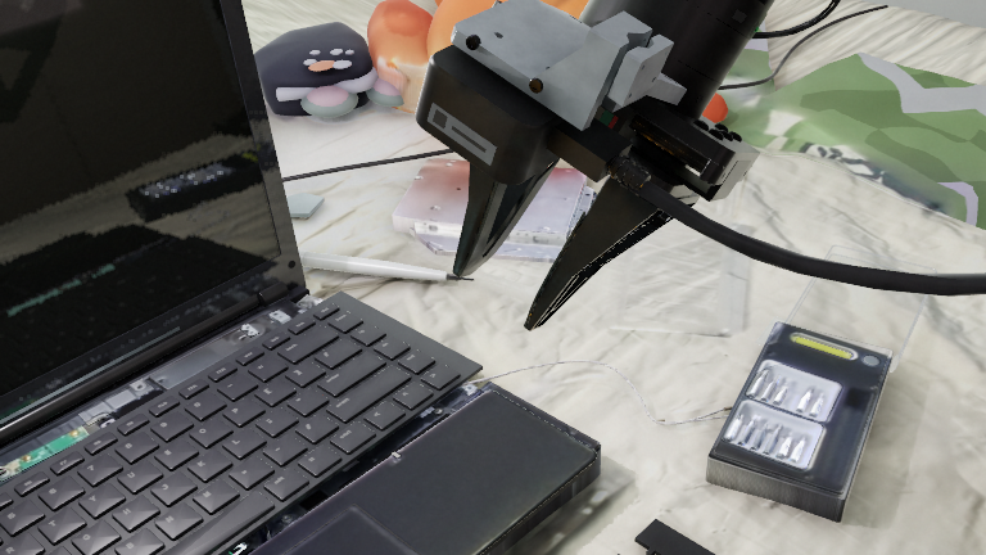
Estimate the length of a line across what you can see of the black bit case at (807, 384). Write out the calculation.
Actual size ≈ 6.5 cm
Endpoints: (755, 364), (876, 411)
Size in the image = √((876 − 755)² + (411 − 364)²) = 130 px
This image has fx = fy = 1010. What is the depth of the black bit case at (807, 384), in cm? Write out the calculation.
Distance from the camera = focal length × actual size ÷ size in the image = 1010 × 6.5 ÷ 130 = 50.5 cm
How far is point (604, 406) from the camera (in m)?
0.545
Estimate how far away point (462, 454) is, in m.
0.491
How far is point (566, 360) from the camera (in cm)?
58.2
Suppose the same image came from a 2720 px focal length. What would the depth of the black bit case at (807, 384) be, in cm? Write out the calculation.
Distance from the camera = focal length × actual size ÷ size in the image = 2720 × 6.5 ÷ 130 = 136.0 cm
